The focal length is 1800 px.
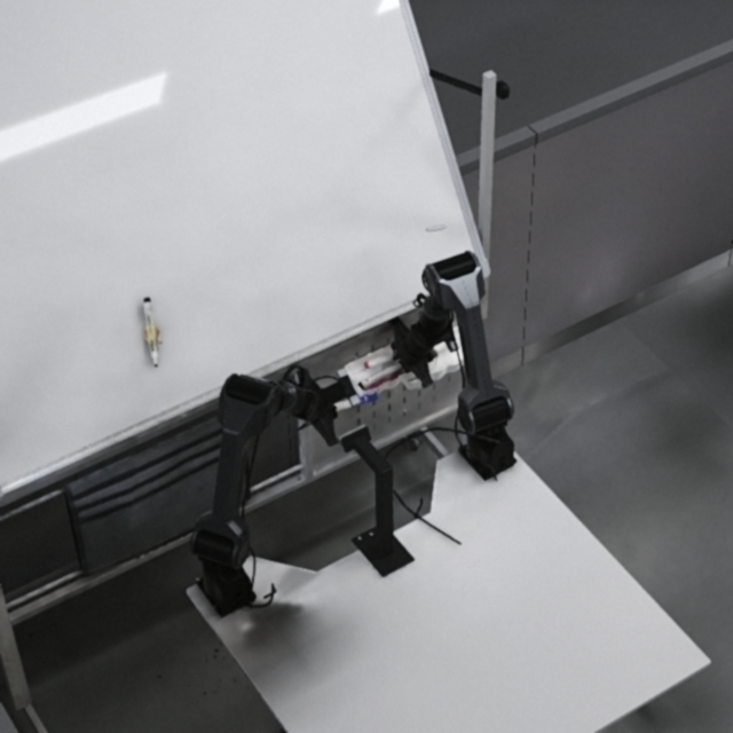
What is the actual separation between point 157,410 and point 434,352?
64.8 centimetres

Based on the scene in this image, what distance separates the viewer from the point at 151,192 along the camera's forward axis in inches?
136.41

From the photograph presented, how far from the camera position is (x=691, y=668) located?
323.0 cm

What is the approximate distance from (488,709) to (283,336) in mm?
892

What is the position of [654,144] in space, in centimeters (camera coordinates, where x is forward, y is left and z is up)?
(446.1, -71.4, 54.9)

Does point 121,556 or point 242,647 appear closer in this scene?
point 242,647

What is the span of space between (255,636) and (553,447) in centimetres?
144.5

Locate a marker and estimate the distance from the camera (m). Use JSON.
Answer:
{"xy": [154, 339], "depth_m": 3.481}

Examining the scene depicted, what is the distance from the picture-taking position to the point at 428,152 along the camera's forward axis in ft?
12.174

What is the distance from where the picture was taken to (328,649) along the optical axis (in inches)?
128.58

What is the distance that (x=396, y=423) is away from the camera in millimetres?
4042

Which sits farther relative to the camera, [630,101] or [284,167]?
[630,101]

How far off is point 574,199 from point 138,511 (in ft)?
4.604

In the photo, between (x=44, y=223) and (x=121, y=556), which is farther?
(x=121, y=556)

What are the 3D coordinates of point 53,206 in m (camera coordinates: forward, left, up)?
(3.385, 0.589, 0.300)

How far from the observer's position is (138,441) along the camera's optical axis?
3584 mm

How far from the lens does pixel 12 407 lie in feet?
11.179

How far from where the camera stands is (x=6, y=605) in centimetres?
368.8
